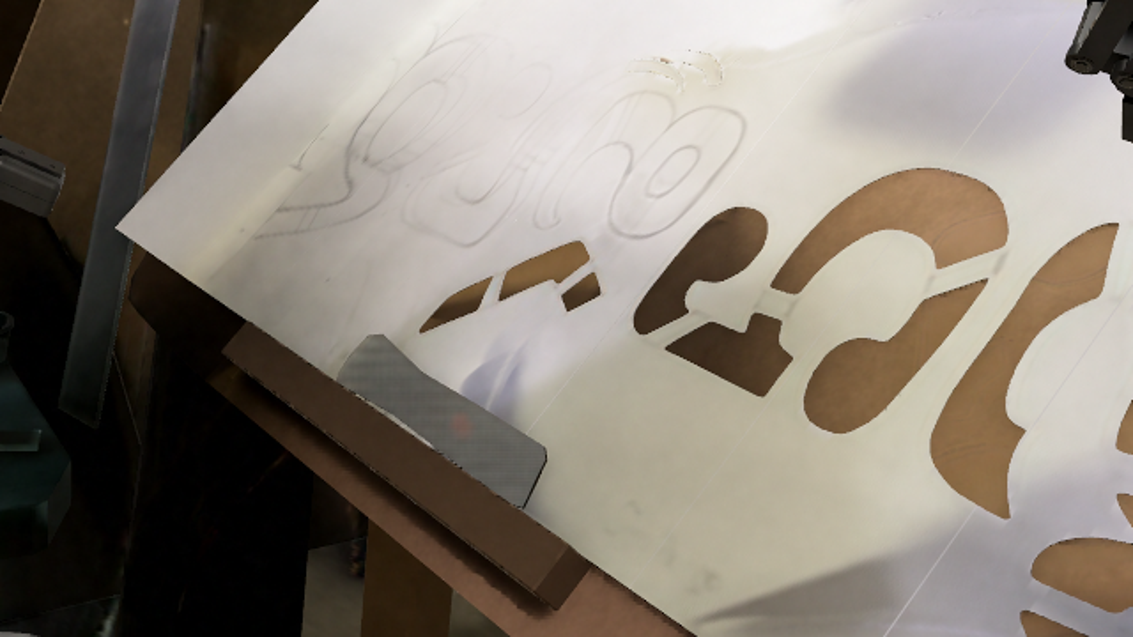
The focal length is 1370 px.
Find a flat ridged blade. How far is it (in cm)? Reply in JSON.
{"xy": [484, 455], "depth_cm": 59.8}
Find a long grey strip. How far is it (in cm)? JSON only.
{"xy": [123, 167], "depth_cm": 97.0}
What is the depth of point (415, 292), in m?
0.705
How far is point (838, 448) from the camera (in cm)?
50.0
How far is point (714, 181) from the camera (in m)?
0.628
